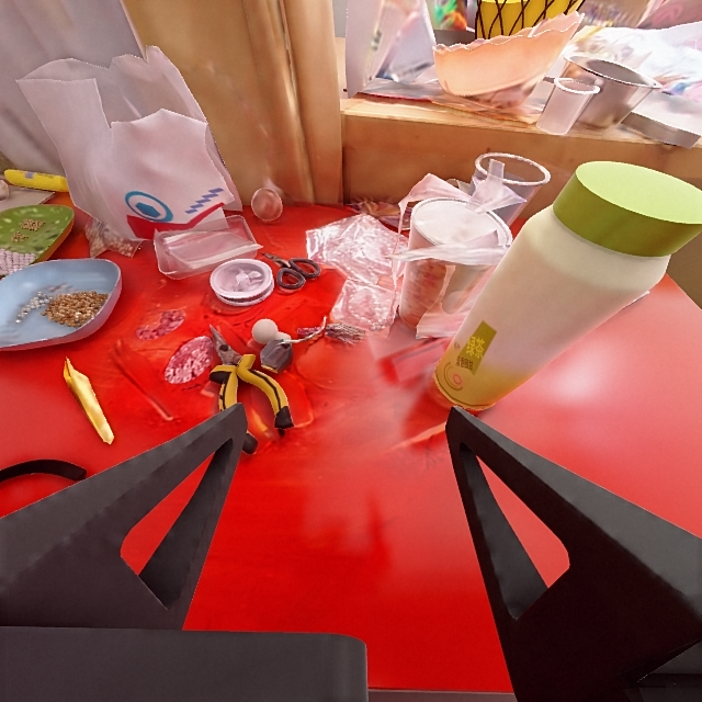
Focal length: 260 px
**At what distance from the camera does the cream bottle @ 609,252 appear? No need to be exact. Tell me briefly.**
12cm.

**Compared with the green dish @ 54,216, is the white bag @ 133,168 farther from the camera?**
no

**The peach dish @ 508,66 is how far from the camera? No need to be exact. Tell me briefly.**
I'd say 34cm.

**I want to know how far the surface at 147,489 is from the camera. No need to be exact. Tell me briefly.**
Roughly 6cm.

